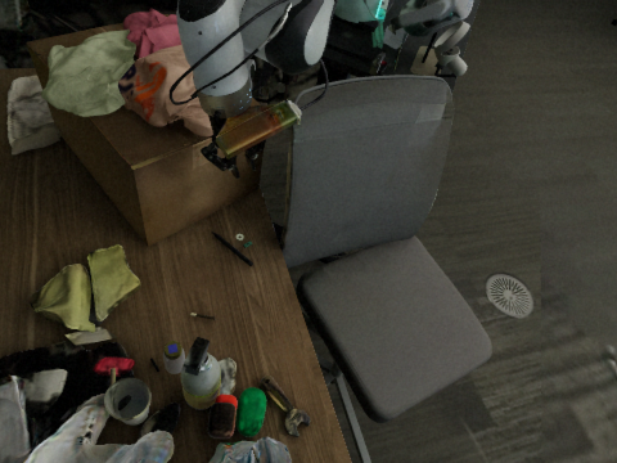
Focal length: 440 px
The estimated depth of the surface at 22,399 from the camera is 77.0 cm.
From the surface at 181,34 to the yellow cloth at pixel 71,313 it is 58.7 cm.
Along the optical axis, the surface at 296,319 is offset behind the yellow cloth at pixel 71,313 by 13.8 cm.
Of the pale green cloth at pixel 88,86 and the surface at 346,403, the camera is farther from the surface at 346,403.
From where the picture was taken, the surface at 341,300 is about 119.7 cm away.
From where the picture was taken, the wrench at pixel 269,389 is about 89.1 cm away.
